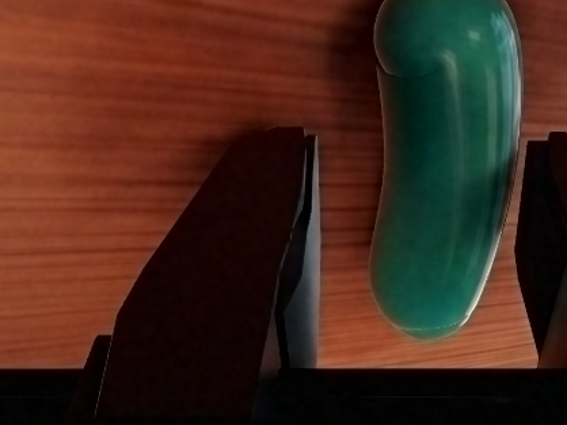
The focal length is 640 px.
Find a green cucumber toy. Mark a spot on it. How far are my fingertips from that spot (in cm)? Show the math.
Where the fingertips would meet: pixel (420, 176), depth: about 10.2 cm
Green cucumber toy: pixel (471, 88), depth: about 8.5 cm
Ahead = object depth - fingertip depth = 8.5 - 10.2 = -1.7 cm
Right of the fingertips: about 0.5 cm
Down from the fingertips: about -1.3 cm
Straight-line distance = sqrt(ahead^2 + right^2 + down^2) = sqrt((-1.7)^2 + 0.5^2 + (-1.3)^2) = 2.2 cm
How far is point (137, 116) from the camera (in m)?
0.090
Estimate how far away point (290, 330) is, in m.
0.067
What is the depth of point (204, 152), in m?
0.098
